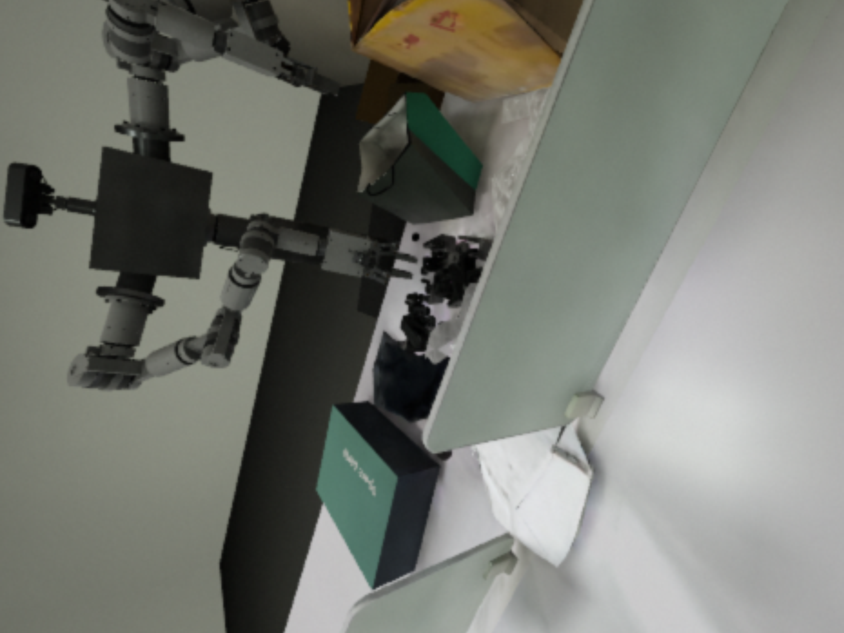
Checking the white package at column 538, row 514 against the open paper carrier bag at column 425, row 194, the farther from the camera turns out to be the open paper carrier bag.
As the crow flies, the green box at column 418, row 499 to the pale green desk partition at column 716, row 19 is 862 mm.
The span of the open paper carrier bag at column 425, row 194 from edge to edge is 272 mm.
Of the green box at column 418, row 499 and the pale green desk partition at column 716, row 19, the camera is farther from the green box.
